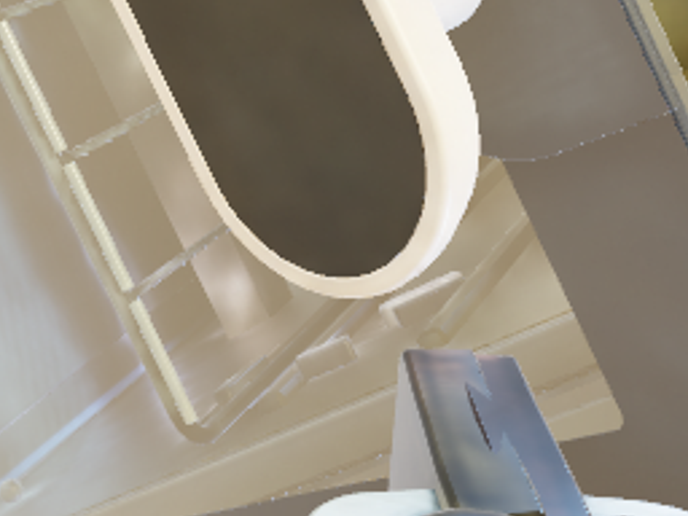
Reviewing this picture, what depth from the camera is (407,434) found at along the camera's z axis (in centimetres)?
16.3

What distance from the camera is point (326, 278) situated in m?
0.133

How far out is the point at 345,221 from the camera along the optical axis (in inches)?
5.11

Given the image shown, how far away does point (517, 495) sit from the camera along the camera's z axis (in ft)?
0.459

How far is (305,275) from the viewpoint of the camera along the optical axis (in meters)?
0.135

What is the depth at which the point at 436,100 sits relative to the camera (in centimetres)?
12.1

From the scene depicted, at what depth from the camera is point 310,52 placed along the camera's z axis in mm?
125

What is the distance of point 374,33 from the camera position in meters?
0.121

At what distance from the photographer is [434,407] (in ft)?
0.512
